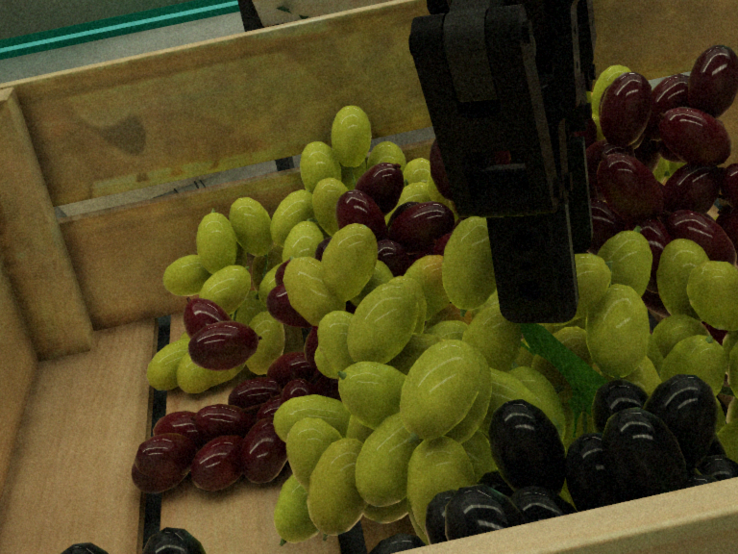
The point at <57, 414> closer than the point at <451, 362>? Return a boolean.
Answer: False
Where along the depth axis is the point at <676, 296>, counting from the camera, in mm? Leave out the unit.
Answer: 358
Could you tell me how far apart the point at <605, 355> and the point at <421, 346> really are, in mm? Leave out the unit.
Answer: 57
